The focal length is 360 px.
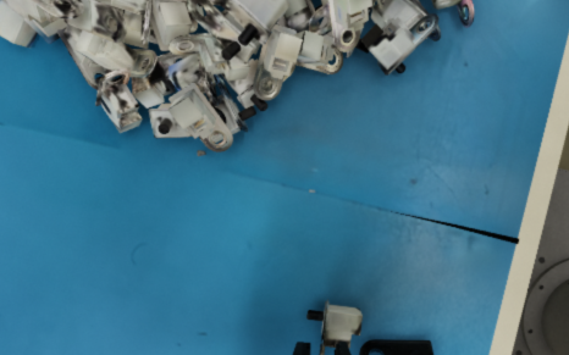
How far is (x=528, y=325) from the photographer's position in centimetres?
63.1

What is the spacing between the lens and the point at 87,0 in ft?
0.633

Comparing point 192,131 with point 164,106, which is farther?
point 164,106

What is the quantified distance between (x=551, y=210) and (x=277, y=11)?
2.318 ft

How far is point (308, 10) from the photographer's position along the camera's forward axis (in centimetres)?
20.2

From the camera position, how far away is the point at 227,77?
20.6cm

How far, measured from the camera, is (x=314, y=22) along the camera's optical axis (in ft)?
0.641

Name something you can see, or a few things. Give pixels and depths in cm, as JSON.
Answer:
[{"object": "white component", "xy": [125, 117], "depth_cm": 22.1}, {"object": "white switch", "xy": [353, 17], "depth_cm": 18.8}]

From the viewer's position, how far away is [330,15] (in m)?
0.197

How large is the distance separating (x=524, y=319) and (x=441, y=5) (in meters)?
0.672

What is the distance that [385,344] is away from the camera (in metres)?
0.214

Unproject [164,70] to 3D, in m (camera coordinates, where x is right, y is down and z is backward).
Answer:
(-0.069, -0.062, -0.220)

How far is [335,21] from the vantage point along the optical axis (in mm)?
195

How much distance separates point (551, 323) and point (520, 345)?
0.077m

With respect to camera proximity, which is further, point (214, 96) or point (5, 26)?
point (5, 26)

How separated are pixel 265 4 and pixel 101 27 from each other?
0.279ft

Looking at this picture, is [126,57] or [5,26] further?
[5,26]

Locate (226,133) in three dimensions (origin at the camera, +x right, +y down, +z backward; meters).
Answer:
(-0.032, -0.025, -0.213)
